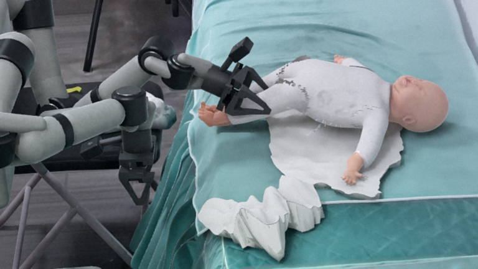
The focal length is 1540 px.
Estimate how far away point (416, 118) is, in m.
3.038
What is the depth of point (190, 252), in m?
2.972
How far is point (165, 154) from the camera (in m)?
4.395
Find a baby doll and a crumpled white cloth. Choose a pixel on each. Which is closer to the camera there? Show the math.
Baby doll: at (337, 89), depth ~ 300.7 cm
Crumpled white cloth: at (259, 228), depth ~ 272.4 cm
Comparison: 272.4 < 300.7
Closer: crumpled white cloth
